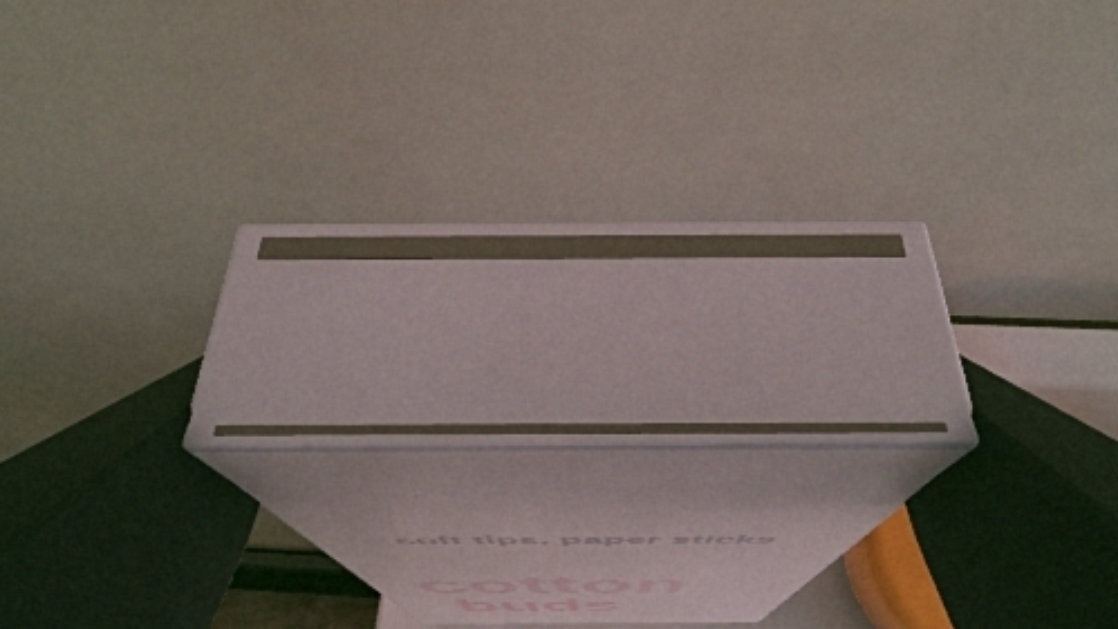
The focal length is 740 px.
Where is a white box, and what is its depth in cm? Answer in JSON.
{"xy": [783, 406], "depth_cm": 6.5}
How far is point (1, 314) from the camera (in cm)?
26.5
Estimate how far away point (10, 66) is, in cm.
14.8
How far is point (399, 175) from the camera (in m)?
0.176
